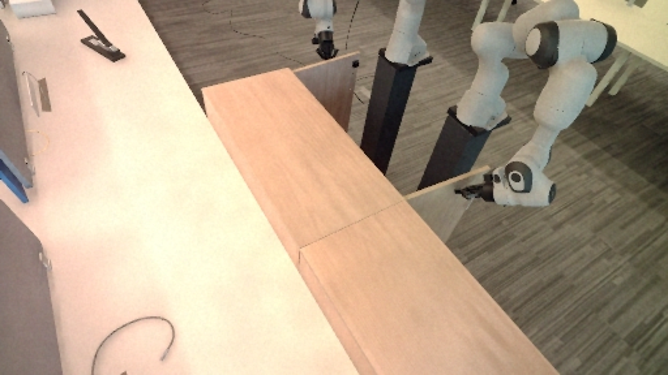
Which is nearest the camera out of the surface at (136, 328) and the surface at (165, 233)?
the surface at (136, 328)
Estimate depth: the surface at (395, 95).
around 6 feet
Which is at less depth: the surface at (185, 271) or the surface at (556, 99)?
the surface at (556, 99)
